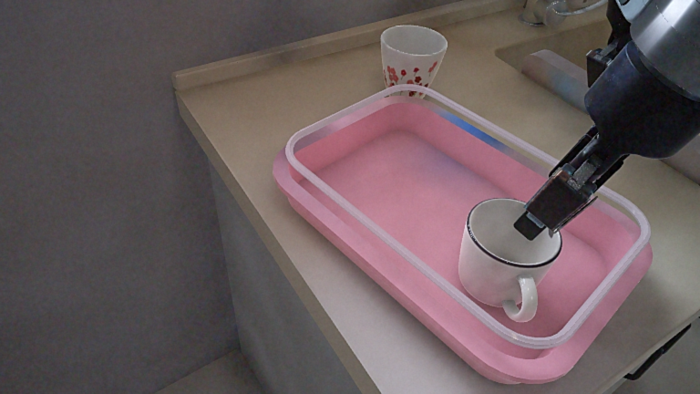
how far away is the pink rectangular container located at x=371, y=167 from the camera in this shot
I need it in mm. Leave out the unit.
593
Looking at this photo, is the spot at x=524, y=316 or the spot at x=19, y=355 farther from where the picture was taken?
spot at x=19, y=355
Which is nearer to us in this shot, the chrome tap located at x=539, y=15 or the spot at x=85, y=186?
spot at x=85, y=186
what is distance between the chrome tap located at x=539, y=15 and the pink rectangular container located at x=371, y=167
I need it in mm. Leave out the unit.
531
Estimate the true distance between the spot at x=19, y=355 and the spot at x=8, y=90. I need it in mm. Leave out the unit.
490
